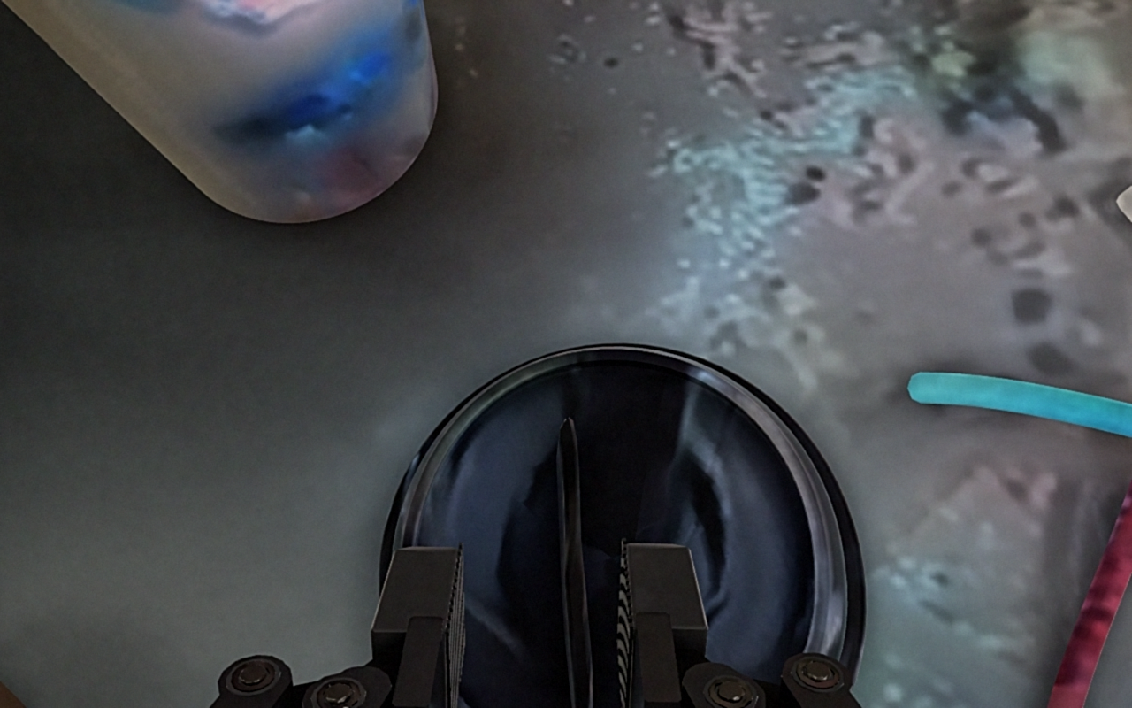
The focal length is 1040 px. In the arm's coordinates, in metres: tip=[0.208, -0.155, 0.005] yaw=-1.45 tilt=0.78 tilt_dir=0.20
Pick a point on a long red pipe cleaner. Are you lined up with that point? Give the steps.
Long red pipe cleaner: pixel (1120, 541)
Going straight down, the gripper lands at: (563, 607)
Offset right in the image ≈ 0.097 m
Offset up in the image ≈ 0.012 m
Image right, in the arm's axes = (cos(yaw), sin(yaw)) = (cos(-1.45), sin(-1.45)) = (0.121, -0.993)
Image up, in the arm's axes = (-sin(yaw), cos(yaw)) = (0.993, 0.121)
Move = offset right × image right + offset up × image up = 0.097 × (0.121, -0.993) + 0.012 × (0.993, 0.121) = (0.024, -0.095) m
Target = tip + move = (0.208, -0.155) + (0.024, -0.095) = (0.232, -0.250) m
Length of the move = √(0.024² + (-0.095)²) = 0.098 m
Lined up (within 0.02 m)? 0.098 ≥ 0.02, so no
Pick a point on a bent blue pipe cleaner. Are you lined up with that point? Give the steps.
Bent blue pipe cleaner: pixel (1017, 393)
Going straight down, the gripper lands at: (563, 607)
Offset right in the image ≈ 0.079 m
Offset up in the image ≈ 0.036 m
Image right, in the arm's axes = (cos(yaw), sin(yaw)) = (cos(-1.45), sin(-1.45)) = (0.121, -0.993)
Image up, in the arm's axes = (-sin(yaw), cos(yaw)) = (0.993, 0.121)
Move = offset right × image right + offset up × image up = 0.079 × (0.121, -0.993) + 0.036 × (0.993, 0.121) = (0.045, -0.074) m
Target = tip + move = (0.208, -0.155) + (0.045, -0.074) = (0.253, -0.229) m
Length of the move = √(0.045² + (-0.074)²) = 0.087 m
Lined up (within 0.02 m)? 0.087 ≥ 0.02, so no
